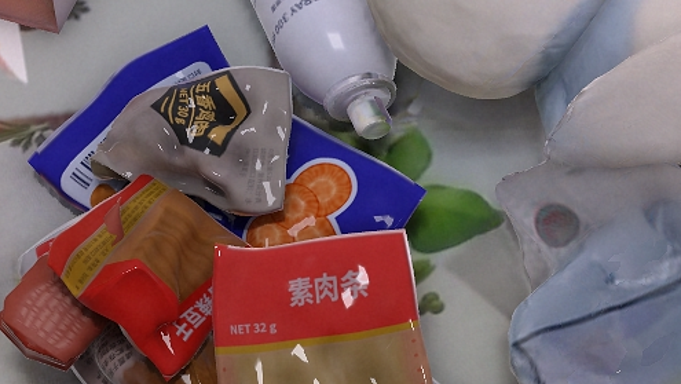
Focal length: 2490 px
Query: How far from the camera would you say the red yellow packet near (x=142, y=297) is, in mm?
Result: About 1030 mm from the camera.
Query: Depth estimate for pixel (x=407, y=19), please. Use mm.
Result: Pixel (x=407, y=19) sits about 1052 mm away.
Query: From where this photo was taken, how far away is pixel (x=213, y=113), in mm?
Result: Depth: 1084 mm.
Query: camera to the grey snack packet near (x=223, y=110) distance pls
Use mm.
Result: Close to 1086 mm.
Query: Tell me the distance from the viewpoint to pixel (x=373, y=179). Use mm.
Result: 1083 mm from the camera.
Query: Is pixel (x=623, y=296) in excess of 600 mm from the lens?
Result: Yes
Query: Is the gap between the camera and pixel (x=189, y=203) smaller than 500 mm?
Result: No
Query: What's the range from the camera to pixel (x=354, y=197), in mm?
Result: Roughly 1083 mm from the viewpoint.
